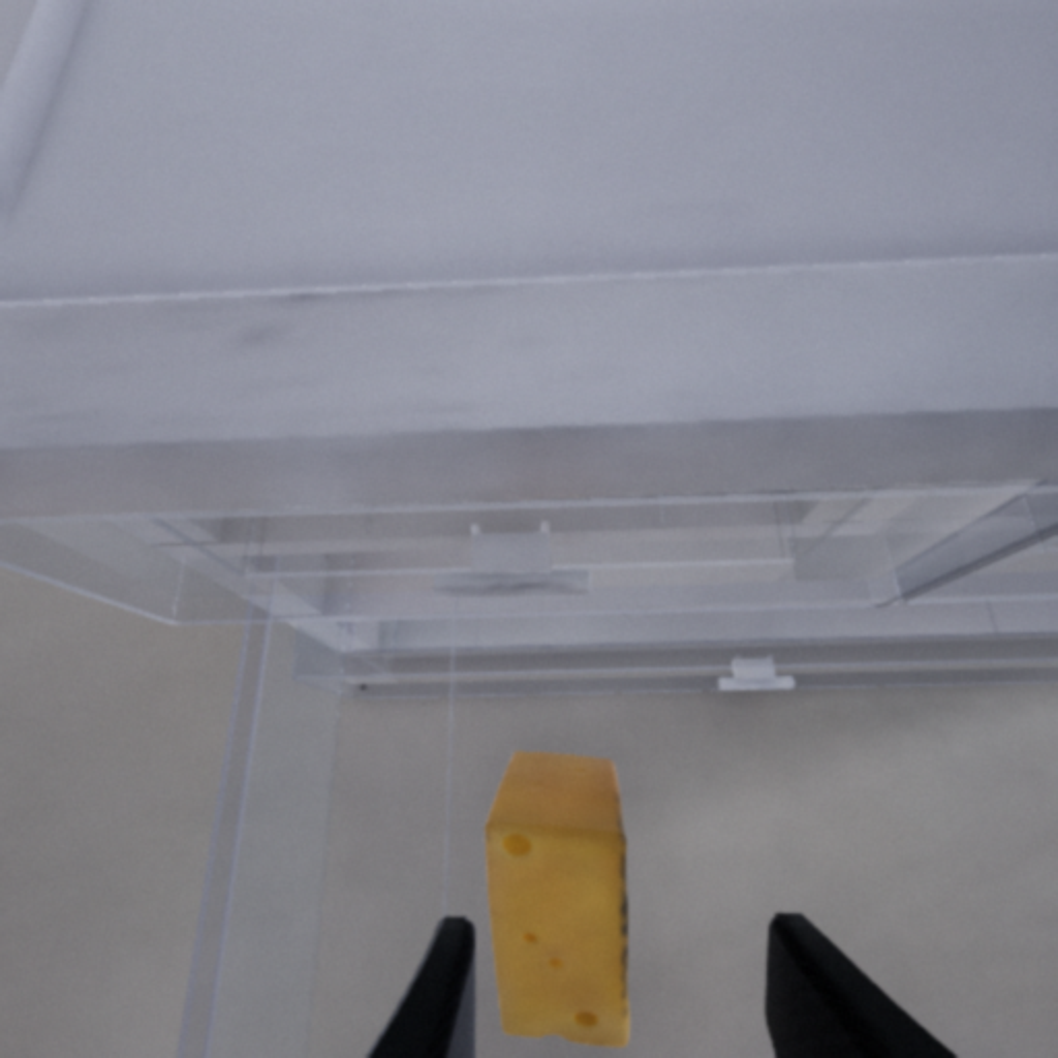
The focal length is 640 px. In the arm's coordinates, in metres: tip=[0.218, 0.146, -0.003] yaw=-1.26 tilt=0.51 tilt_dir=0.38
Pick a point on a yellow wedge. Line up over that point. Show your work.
Yellow wedge: pixel (573, 817)
Spot straight below the gripper: (602, 912)
Offset right in the image ~ -0.006 m
Offset up in the image ~ 0.021 m
Image right, in the arm's axes = (cos(yaw), sin(yaw)) = (cos(-1.26), sin(-1.26)) = (0.306, -0.952)
Image up, in the arm's axes = (-sin(yaw), cos(yaw)) = (0.952, 0.306)
Move = offset right * image right + offset up * image up = -0.006 * (0.306, -0.952) + 0.021 * (0.952, 0.306) = (0.018, 0.012) m
New position = tip + move = (0.218, 0.146) + (0.018, 0.012) = (0.236, 0.158) m
Length of the move = sqrt(0.018**2 + 0.012**2) = 0.022 m
Lined up before the move (within 0.02 m)? 0.022 >= 0.02, so no
